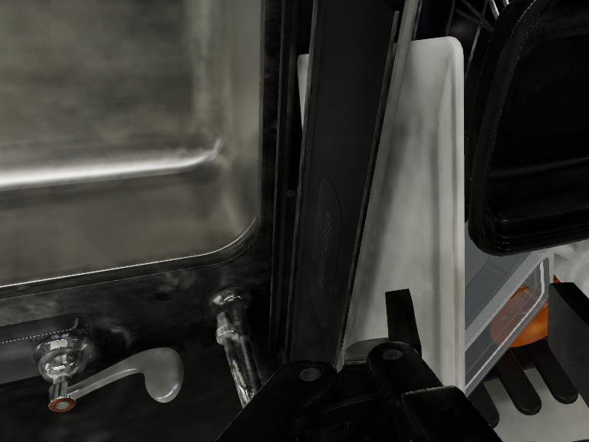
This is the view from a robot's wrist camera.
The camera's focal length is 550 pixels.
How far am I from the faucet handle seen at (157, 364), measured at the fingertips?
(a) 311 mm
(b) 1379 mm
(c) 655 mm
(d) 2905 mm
a
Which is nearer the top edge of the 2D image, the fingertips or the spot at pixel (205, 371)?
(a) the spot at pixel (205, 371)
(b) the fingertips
b
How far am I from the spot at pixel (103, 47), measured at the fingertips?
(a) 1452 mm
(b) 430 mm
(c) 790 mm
b
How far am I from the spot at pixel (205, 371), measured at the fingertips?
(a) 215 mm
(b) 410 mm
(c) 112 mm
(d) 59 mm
b
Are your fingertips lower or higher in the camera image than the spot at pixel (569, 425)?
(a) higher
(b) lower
a
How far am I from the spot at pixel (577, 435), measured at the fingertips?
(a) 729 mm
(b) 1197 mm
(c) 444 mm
c
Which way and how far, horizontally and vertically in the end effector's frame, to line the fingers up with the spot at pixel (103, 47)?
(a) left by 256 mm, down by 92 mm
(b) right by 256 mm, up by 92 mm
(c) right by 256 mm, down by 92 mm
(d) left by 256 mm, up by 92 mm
d
